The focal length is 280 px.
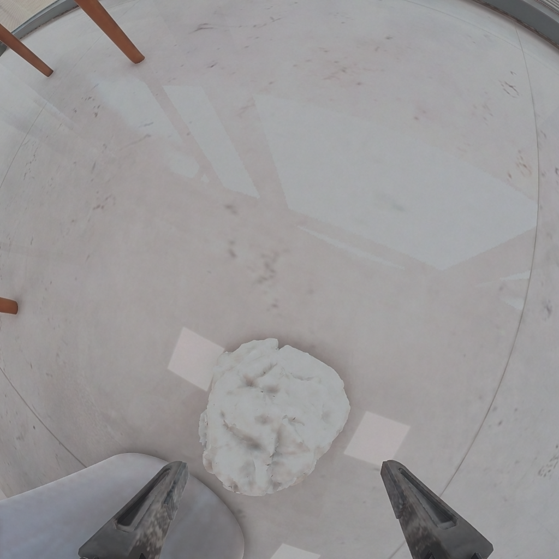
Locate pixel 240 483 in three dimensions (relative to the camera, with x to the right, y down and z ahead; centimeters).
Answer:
(-2.1, 11.0, 12.2)

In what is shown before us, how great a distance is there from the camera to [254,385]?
0.508ft

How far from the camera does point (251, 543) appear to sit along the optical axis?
0.631 feet

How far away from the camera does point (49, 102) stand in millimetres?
340

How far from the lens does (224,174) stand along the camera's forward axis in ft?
0.809

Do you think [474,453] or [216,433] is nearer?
[216,433]

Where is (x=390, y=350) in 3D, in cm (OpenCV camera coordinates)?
(8.7, 5.6, 20.5)

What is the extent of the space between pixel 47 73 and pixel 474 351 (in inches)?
35.12

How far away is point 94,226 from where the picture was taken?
0.867 feet

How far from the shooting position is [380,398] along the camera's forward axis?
0.657 feet

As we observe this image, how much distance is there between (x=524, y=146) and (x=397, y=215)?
0.663 ft

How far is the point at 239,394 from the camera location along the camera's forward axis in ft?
0.455

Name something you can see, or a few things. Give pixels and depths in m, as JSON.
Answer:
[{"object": "white crumpled trash", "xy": [251, 424], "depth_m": 0.128}, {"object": "white chair", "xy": [102, 22], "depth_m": 0.207}]

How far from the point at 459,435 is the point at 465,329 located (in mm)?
95

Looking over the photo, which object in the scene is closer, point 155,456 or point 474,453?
point 474,453

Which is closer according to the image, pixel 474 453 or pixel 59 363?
pixel 474 453

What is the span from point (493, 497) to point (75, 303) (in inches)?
19.34

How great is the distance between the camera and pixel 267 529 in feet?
0.635
